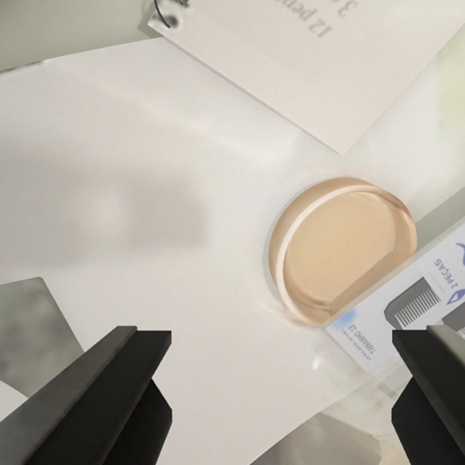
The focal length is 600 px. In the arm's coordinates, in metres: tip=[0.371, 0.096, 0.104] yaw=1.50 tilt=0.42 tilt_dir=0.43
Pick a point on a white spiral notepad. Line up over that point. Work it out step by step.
White spiral notepad: at (245, 12)
Where the gripper would land: (203, 136)
Offset right in the picture ~ 0.020 m
Offset up in the picture ~ 0.056 m
Picture right, in the arm's axes = (cos(yaw), sin(yaw)) = (cos(1.50), sin(1.50)) = (0.071, 0.997)
Picture up, in the arm's axes = (-sin(yaw), cos(yaw)) = (-0.997, 0.071)
Move = offset right * picture right + offset up * picture up = 0.020 * (0.071, 0.997) + 0.056 * (-0.997, 0.071) = (-0.054, 0.024) m
New position = tip + move = (0.371, 0.096) + (-0.054, 0.024) = (0.317, 0.120) m
Distance to move = sqrt((-0.054)**2 + 0.024**2) = 0.059 m
Lined up to begin with (within 0.02 m)? 0.059 >= 0.02, so no
